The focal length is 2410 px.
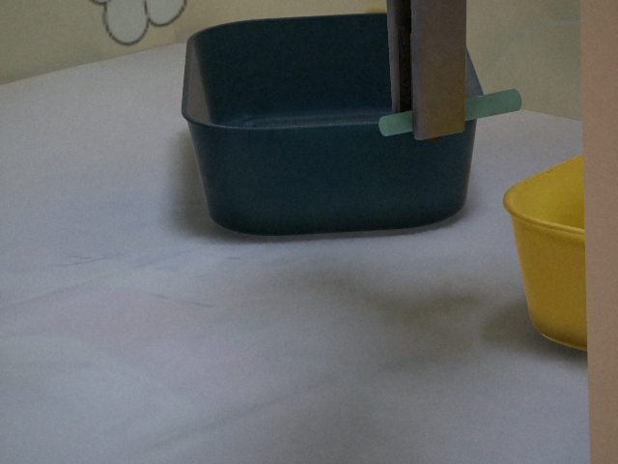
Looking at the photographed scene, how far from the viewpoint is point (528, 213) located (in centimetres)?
114.3

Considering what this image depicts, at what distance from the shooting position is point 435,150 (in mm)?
1261

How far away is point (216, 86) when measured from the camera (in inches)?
57.57

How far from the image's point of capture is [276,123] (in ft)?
4.854

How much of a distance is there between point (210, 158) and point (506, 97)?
0.199 meters

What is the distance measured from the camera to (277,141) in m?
1.251

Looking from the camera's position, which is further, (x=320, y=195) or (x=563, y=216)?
(x=320, y=195)

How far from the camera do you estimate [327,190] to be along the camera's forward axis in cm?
126.5

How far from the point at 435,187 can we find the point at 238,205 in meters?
0.105

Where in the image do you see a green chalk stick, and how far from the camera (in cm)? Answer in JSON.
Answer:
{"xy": [502, 100], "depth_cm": 113.6}

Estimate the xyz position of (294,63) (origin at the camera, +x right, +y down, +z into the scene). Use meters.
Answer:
(-0.009, -0.103, 1.478)

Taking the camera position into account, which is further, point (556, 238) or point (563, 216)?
point (563, 216)

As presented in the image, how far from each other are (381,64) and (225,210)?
0.236 meters

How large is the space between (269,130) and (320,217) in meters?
0.058

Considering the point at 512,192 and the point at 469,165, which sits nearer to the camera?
the point at 512,192

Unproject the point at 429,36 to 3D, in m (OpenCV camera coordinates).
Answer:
(0.055, -0.089, 1.094)

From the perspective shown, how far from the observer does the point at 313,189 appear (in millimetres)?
1265

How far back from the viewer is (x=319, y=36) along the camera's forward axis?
4.842 feet
